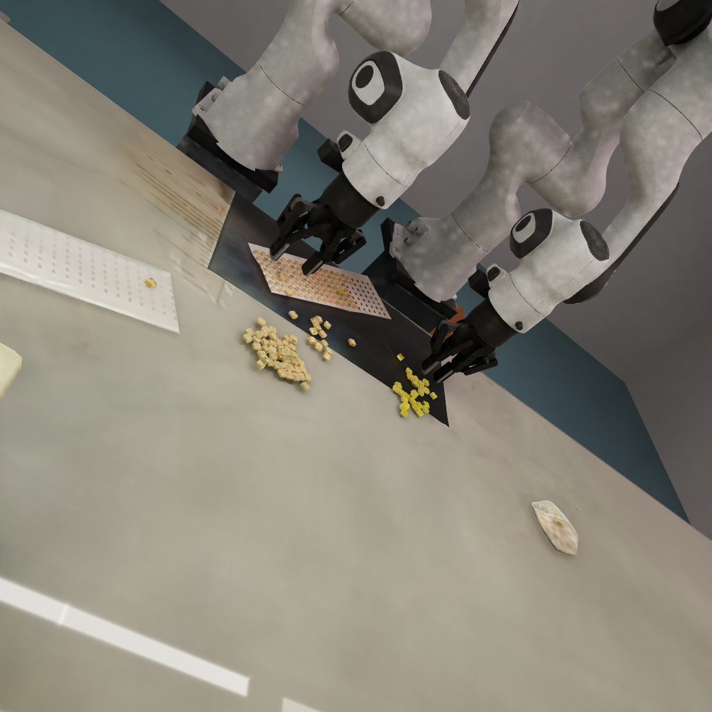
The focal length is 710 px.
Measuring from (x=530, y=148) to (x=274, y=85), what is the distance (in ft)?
1.504

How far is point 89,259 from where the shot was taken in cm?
80.8

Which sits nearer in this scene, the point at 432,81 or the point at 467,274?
the point at 432,81

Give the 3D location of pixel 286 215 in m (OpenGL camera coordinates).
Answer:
(-0.098, 0.196, -0.991)

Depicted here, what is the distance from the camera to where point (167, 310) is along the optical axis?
0.847 metres

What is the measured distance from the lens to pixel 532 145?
1.252 m

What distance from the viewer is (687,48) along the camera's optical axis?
3.398 ft

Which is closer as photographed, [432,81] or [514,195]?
[432,81]

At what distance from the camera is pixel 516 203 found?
1343 mm

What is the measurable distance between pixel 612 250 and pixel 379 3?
0.525m

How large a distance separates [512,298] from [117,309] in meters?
0.577

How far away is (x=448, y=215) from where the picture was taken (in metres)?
1.394

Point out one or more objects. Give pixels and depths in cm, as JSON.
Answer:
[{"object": "white perforated sheet", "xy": [108, 287], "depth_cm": 80.0}, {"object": "whitish wrapper", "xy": [552, 528], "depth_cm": 116.2}]

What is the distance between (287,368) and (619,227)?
1.931 feet

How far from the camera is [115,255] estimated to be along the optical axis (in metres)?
0.845

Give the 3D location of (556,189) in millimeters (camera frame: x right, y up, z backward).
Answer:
(366, 304, -1294)

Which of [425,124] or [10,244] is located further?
[425,124]

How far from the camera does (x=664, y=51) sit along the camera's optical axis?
3.735 ft
